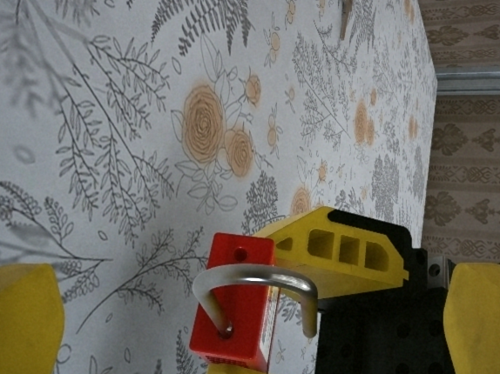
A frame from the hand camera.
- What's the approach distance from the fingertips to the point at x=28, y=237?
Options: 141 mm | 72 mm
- 72 mm
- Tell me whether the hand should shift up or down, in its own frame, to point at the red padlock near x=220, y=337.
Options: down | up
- down
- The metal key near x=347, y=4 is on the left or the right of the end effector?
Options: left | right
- right
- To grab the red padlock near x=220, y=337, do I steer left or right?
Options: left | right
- left
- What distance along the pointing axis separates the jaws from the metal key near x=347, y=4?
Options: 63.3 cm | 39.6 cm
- 39.6 cm
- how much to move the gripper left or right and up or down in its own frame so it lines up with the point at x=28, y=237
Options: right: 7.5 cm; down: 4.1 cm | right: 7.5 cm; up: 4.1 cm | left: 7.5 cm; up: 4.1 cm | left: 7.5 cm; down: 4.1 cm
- left: 7.5 cm; down: 4.1 cm
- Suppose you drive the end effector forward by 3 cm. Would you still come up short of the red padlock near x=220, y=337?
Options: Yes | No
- Yes
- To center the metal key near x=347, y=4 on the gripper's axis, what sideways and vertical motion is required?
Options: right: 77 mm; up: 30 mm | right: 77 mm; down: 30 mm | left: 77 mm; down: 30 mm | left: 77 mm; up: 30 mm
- right: 77 mm; down: 30 mm
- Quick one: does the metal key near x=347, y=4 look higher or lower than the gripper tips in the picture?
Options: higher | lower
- higher
